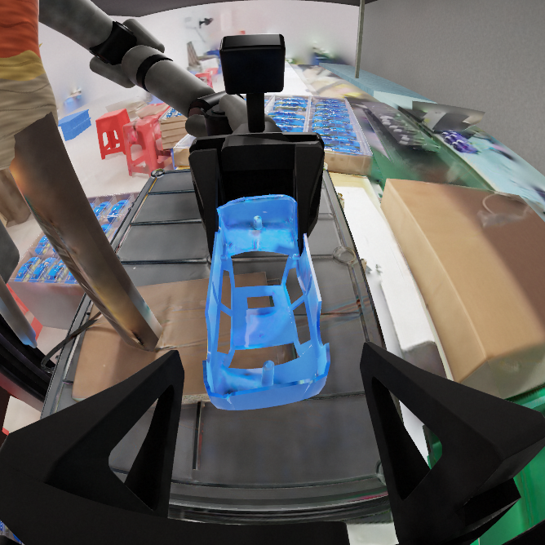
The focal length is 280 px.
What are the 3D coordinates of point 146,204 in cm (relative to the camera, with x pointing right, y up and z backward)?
(-16.4, 8.8, -33.7)

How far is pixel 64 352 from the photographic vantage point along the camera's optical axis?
18.9 cm

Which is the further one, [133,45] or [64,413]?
[133,45]

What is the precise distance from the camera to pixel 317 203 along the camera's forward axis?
0.692 feet

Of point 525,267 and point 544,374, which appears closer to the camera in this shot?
point 544,374

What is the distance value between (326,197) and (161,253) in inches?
8.00

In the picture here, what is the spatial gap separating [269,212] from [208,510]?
24.0 cm

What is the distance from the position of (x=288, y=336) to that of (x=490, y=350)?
0.23 meters

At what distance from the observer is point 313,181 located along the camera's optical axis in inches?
6.61

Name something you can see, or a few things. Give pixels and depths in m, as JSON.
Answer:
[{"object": "cable", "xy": [72, 336], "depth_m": 0.182}]

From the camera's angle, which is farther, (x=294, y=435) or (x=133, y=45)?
(x=133, y=45)

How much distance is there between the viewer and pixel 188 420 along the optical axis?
6.34 inches

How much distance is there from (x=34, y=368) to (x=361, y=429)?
1.970 ft

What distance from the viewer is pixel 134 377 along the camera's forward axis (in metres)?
0.08

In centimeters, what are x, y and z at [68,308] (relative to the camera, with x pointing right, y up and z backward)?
(-61.7, -11.0, -70.5)

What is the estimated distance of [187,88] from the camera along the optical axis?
0.30 meters

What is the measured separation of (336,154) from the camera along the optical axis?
1.843ft

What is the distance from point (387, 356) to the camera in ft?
0.29
